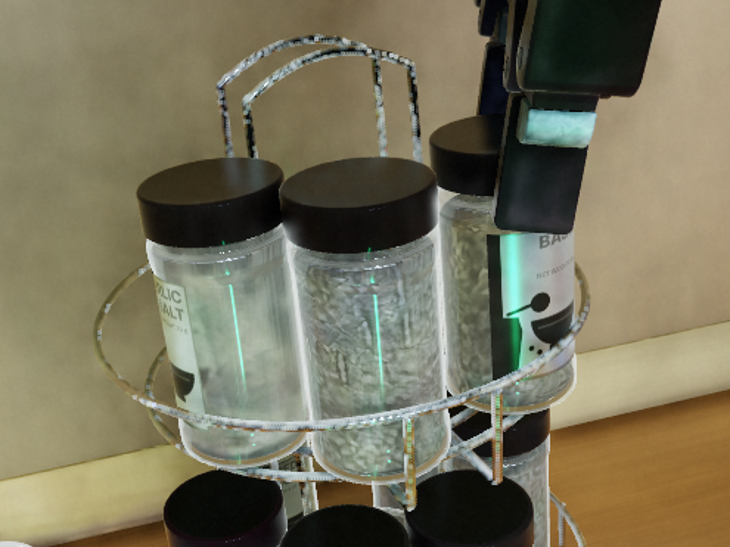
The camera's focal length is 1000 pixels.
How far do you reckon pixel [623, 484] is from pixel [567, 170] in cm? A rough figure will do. Around 30 cm, point to point.
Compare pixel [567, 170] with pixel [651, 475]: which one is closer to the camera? Pixel [567, 170], by the look of it.
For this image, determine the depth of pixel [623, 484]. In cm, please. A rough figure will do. I'd estimate 53 cm.
